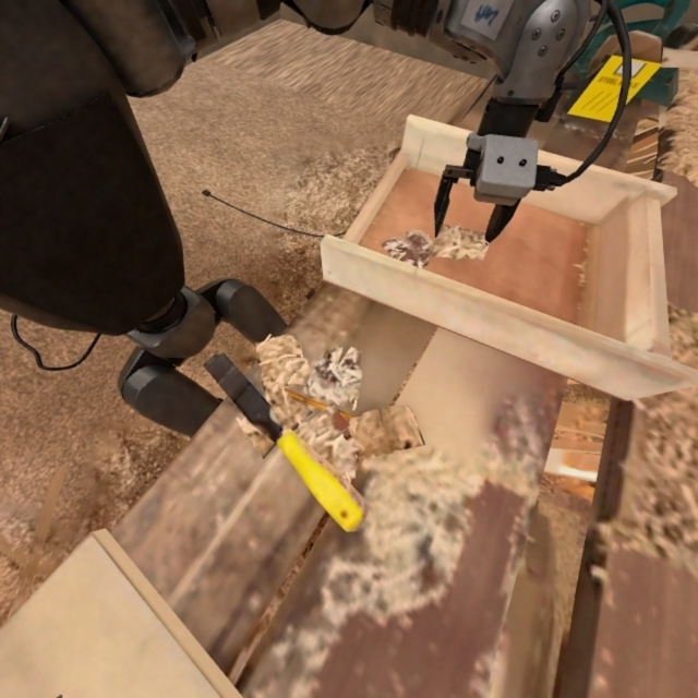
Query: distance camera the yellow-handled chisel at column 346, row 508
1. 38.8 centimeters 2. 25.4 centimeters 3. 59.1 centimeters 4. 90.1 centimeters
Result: 2.
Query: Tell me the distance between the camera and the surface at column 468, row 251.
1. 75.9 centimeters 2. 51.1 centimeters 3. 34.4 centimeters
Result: 3.
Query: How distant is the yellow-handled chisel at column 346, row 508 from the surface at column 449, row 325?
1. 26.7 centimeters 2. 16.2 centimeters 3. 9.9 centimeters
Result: 1.
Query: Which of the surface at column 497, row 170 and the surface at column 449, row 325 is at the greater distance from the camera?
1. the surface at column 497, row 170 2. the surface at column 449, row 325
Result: 2.
